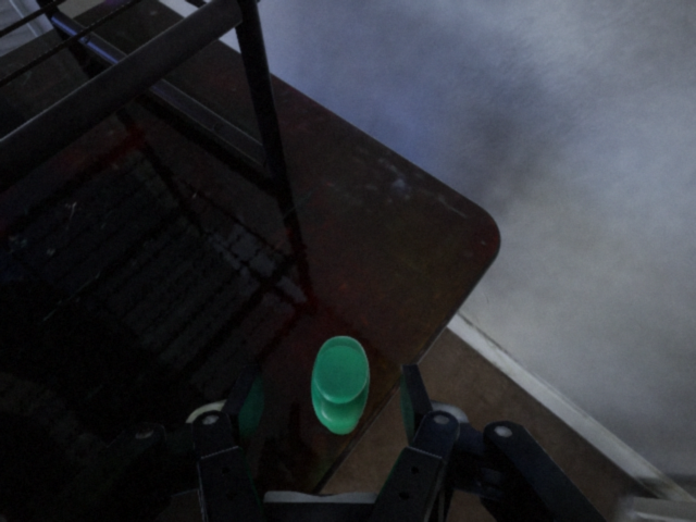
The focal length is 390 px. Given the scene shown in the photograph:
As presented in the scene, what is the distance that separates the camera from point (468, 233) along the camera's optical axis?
0.980 ft

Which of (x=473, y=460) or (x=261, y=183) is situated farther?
(x=261, y=183)

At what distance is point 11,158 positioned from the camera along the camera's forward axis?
0.476 feet

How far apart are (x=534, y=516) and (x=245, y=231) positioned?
250 millimetres

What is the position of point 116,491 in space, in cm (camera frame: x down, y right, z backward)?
(6.2, -6.2, -10.5)

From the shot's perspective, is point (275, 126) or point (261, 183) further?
point (261, 183)

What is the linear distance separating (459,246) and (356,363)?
0.550 feet

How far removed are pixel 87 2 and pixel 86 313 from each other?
3.746 feet

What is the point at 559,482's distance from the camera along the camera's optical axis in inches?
4.01

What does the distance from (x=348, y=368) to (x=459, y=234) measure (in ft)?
0.584

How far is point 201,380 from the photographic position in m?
0.249

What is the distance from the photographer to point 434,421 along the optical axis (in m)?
0.127

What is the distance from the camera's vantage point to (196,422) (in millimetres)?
126

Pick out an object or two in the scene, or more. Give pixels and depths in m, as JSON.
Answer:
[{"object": "black metal shoe rack", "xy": [177, 42], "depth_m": 0.174}]

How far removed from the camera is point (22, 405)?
0.241 metres

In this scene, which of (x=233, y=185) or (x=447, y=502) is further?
(x=233, y=185)

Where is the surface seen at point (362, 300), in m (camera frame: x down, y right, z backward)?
(0.028, 0.010, -0.274)

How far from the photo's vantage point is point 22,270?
28.0 cm
